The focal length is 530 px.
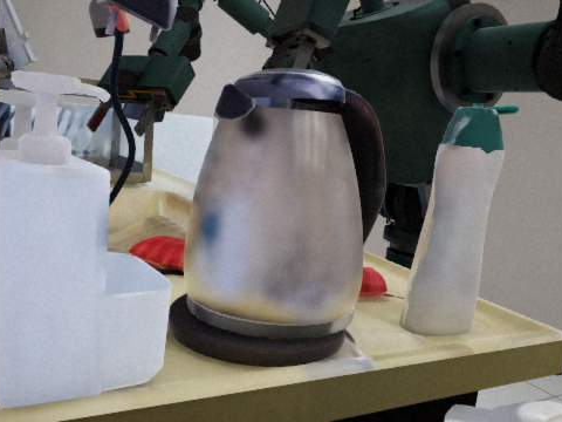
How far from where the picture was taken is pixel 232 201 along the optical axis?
0.393 metres

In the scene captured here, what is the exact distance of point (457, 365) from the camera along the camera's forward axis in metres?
0.430

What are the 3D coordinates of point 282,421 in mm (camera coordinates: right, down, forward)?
(1, 140, 352)

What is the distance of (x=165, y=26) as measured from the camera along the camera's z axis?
0.264 meters

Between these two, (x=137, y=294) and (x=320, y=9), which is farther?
(x=320, y=9)

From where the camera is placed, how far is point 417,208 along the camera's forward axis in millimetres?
1039

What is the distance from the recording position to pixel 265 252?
0.386m

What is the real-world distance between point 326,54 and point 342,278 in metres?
0.409

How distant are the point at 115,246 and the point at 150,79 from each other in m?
0.347

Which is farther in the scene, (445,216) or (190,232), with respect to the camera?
(445,216)

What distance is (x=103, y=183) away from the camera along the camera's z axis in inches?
11.11

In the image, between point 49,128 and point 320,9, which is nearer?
point 49,128

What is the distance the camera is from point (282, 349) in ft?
1.262

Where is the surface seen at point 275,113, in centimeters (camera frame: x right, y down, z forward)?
(-0.4, -7.3, 39.6)

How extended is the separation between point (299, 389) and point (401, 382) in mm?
92

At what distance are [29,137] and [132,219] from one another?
886 mm

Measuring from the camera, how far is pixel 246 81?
0.403 meters
